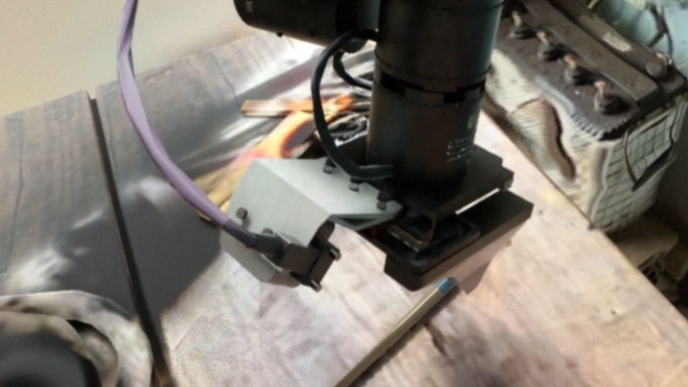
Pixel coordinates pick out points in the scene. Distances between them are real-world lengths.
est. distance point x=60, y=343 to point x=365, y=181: 0.284 metres
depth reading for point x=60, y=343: 0.468 metres
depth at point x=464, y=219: 0.329 metres
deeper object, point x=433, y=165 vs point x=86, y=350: Point x=86, y=350
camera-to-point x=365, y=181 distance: 0.324 metres
